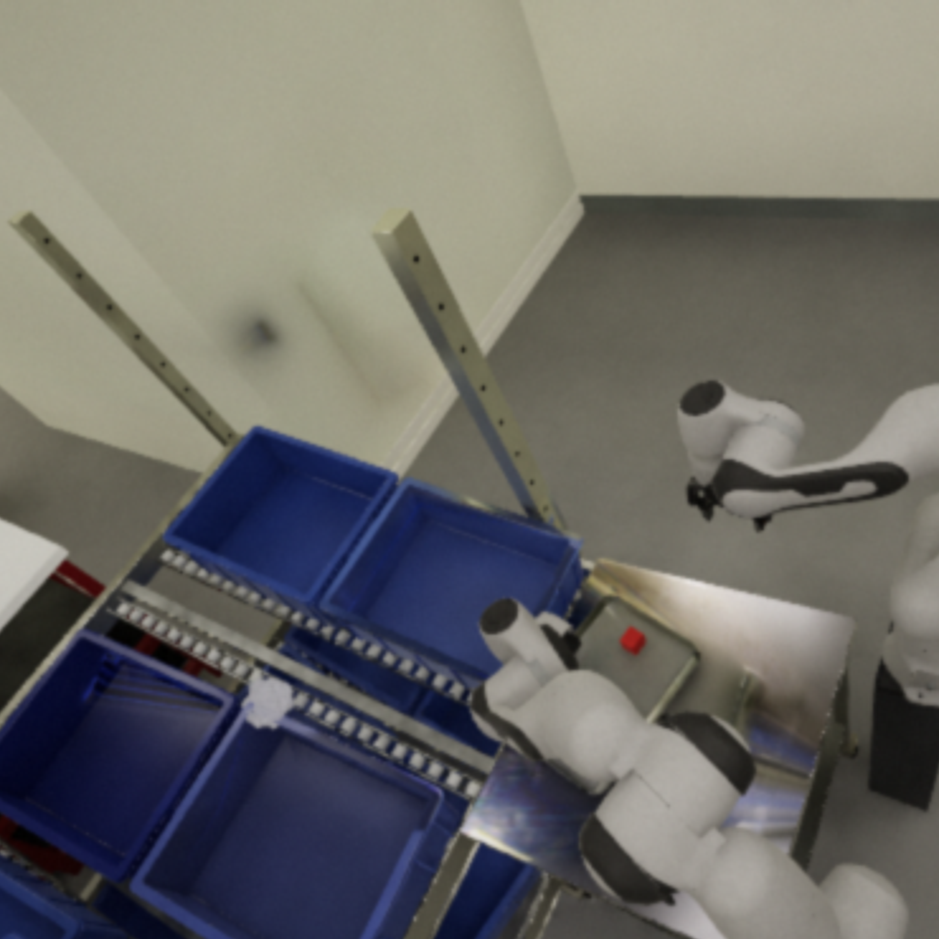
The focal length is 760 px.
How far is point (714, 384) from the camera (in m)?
1.107
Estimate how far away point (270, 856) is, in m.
1.510
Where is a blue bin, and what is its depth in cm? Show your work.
Location: (303, 541)
Edge pixels: (247, 588), (309, 441)
Size in pixels = sqrt((309 - 247)^2 + (588 - 441)^2) = 160 px
Physical size: about 38.6 cm
Distance from the camera = focal length * physical size / size in pixels = 760 * 38.6 / 160 = 183.3 cm
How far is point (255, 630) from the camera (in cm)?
291.6
